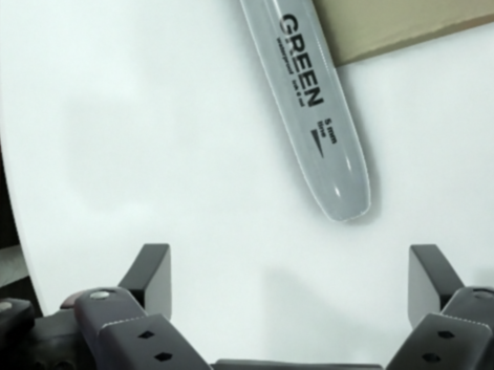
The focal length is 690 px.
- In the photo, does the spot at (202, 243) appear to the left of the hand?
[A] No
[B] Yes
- B
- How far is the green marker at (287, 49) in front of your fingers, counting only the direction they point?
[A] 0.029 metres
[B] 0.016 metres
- A
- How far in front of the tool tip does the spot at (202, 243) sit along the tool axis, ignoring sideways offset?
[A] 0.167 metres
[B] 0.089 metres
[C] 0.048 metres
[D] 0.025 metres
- C
